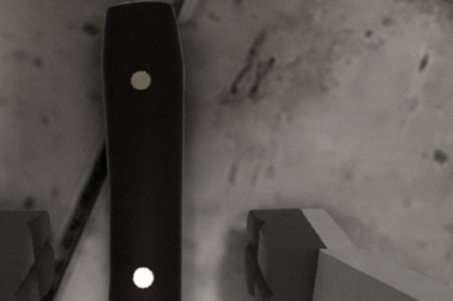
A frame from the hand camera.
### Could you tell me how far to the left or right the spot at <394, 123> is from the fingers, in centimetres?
right 5.8 cm

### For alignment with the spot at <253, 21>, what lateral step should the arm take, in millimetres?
right 25 mm

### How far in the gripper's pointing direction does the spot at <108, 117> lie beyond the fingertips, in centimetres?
0.7 cm

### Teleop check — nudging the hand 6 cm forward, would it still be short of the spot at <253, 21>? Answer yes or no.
no

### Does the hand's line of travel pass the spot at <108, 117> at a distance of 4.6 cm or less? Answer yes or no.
yes

